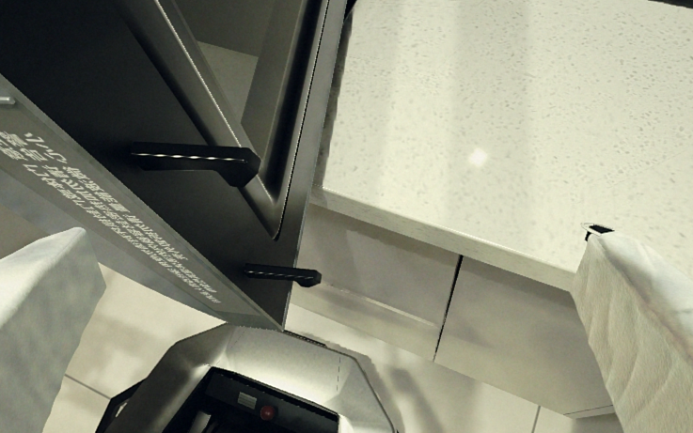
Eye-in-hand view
Q1. depth from camera for the surface at x=94, y=281
Report lengths in meters.
A1. 0.089 m

Q2. depth from camera for the surface at x=325, y=275
Report lengths in meters.
A2. 0.713 m

Q3. depth from camera for the surface at x=518, y=134
Report lengths in meters.
A3. 0.369 m

Q4. depth from camera for the surface at x=57, y=18
Report lengths in meters.
A4. 0.105 m

Q5. depth from camera for the surface at x=631, y=5
Report lengths in meters.
A5. 0.410 m

Q6. depth from camera for the surface at x=531, y=332
Report lengths in meters.
A6. 0.548 m

Q7. Checking: how far is the surface at x=526, y=296 from my camera right now? Report lengths in meters.
A7. 0.454 m

